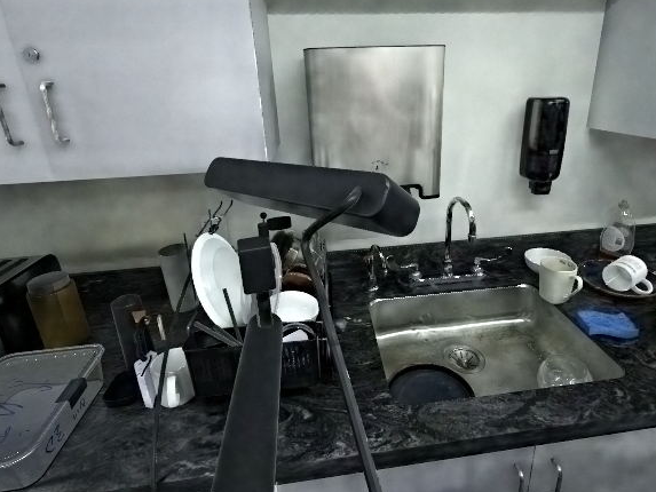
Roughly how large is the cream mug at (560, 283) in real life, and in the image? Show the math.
Real size ~ 13.0 cm
Opposite edges: (560, 257), (560, 303)
Size in the image = 303 - 257 = 46 px
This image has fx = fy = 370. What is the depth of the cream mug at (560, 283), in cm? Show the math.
Distance = focal length * real size / size in the image = 370 * 13.0 / 46 = 104.6 cm
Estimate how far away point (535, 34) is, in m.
1.057
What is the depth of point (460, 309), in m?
1.158
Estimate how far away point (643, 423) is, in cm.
71.0
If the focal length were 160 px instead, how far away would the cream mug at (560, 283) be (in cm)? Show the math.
Distance = focal length * real size / size in the image = 160 * 13.0 / 46 = 45.2 cm
